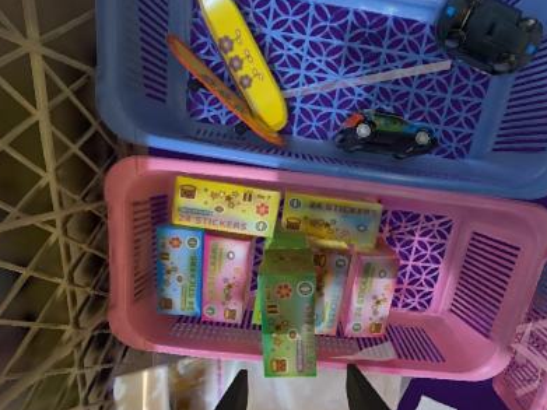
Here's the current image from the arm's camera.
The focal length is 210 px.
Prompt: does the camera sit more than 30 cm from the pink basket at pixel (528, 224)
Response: no

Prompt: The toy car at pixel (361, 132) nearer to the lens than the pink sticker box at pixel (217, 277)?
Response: yes

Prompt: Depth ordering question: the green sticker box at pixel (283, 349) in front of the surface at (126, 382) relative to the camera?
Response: yes

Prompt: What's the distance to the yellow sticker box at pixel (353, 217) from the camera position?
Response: 13.5 cm

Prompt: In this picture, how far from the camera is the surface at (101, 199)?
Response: 15.8 cm

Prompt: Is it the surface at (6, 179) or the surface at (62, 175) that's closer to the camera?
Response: the surface at (6, 179)

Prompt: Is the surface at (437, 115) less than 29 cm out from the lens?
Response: yes

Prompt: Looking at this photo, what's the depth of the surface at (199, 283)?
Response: 15.6 cm

